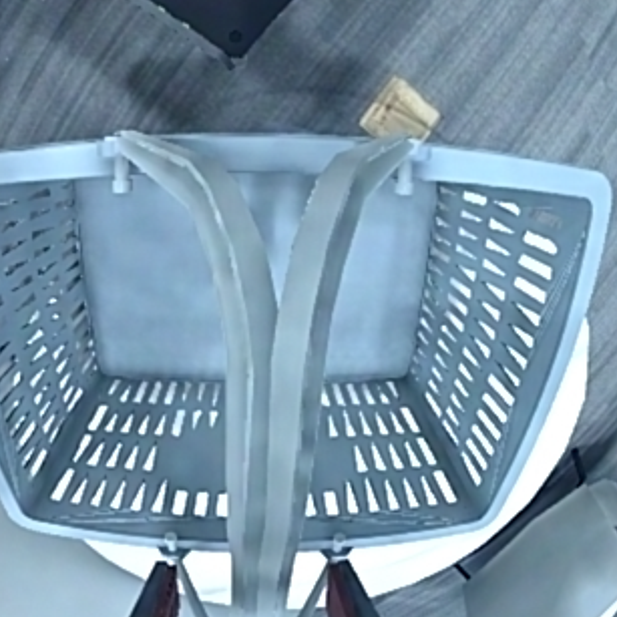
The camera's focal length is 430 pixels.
Q: distance from camera to the surface at (310,567)? In millimetres, please.
A: approx. 619 millimeters
Q: How far from the camera would you say the grey basket at pixel (197,244) is? In millimetres, please.
A: approx. 368 millimeters
Q: I need the actual distance from the surface at (91,338) to the grey basket at pixel (197,244), not the on-screen one. In millimetres, please.
A: approx. 148 millimeters
Q: How do the surface at (473,603) and the surface at (388,49) compare, which is closer to the camera?
A: the surface at (388,49)
Q: What is the distance between the camera and the surface at (47,372)? In millimetres, please.
A: approx. 297 millimeters
